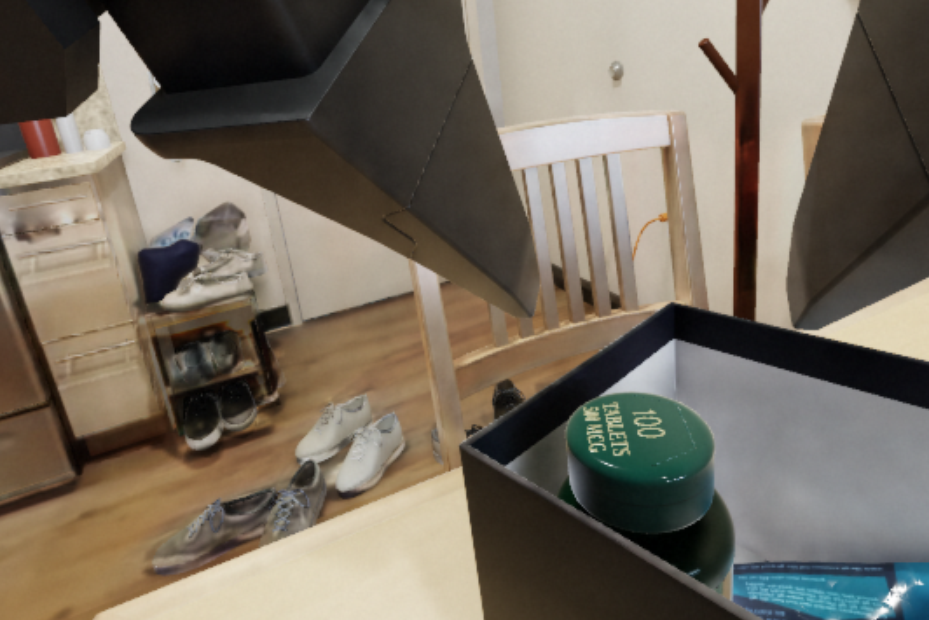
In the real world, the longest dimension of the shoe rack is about 0.71 m.
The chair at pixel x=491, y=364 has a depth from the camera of 0.87 m.
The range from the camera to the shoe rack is 1.81 m.
